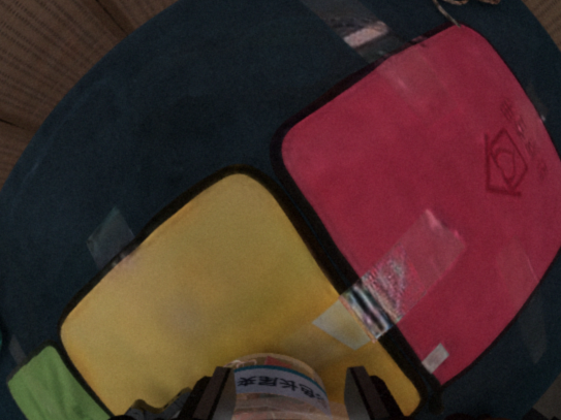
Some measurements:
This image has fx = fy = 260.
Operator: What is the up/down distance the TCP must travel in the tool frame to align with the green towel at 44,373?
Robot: down by 0.124 m
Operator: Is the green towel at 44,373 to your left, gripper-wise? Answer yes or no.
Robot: yes
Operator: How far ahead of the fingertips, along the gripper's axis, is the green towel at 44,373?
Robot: ~0.083 m
